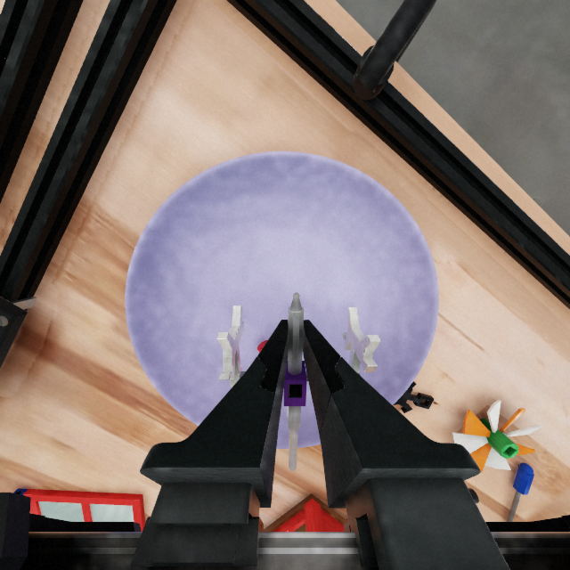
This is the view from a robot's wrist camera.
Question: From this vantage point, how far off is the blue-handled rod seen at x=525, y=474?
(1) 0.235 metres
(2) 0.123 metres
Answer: 1

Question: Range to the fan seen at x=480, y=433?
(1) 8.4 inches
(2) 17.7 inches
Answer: 1

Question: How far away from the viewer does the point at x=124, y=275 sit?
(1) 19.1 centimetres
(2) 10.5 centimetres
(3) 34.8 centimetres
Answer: 1

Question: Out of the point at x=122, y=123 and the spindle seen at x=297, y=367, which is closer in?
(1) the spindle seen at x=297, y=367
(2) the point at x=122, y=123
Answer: 1

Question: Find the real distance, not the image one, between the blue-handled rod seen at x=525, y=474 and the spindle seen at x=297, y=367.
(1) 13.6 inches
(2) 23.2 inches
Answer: 1

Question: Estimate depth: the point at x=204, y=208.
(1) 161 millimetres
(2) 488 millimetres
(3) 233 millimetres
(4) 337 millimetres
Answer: 1

